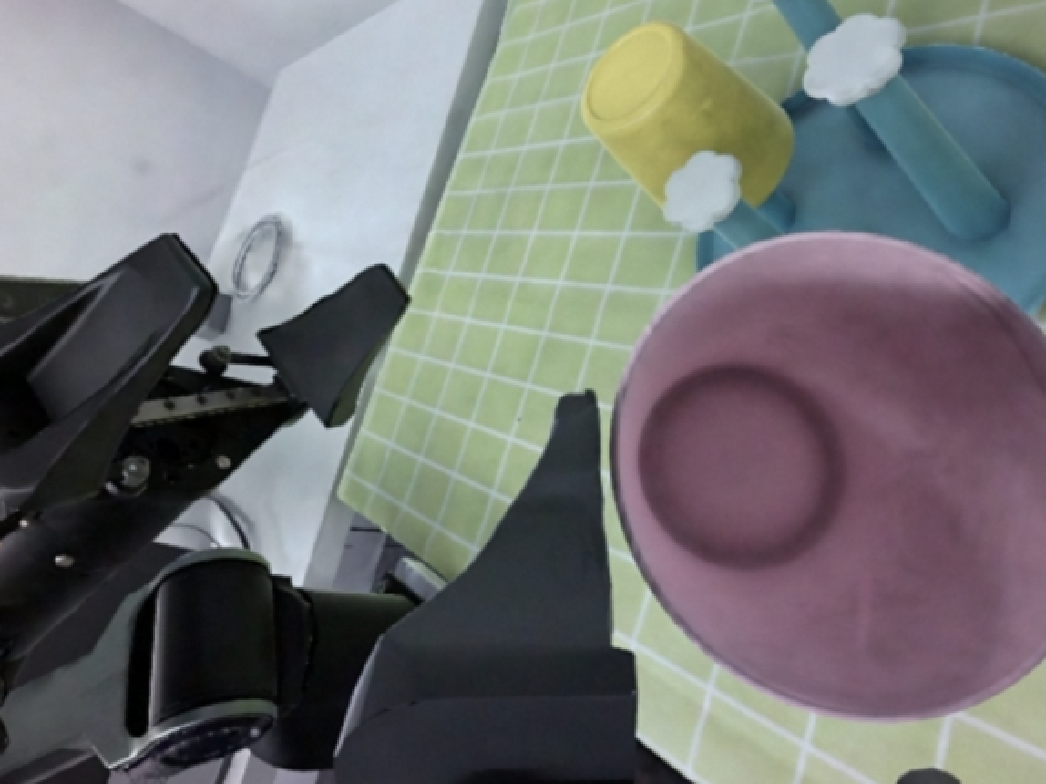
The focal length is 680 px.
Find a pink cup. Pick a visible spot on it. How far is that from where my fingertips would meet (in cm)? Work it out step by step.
Where the fingertips would meet: at (821, 429), depth ~ 11.9 cm
Pink cup: at (806, 458), depth ~ 18.3 cm
Ahead = object depth - fingertip depth = 18.3 - 11.9 = 6.4 cm
Right of the fingertips ~ 2.4 cm
Down from the fingertips ~ 1.8 cm
Distance = sqrt(ahead**2 + right**2 + down**2) = sqrt(6.4**2 + 2.4**2 + 1.8**2) = 7.1 cm
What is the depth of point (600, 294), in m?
0.462
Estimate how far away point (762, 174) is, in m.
0.317
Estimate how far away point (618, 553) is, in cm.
38.6
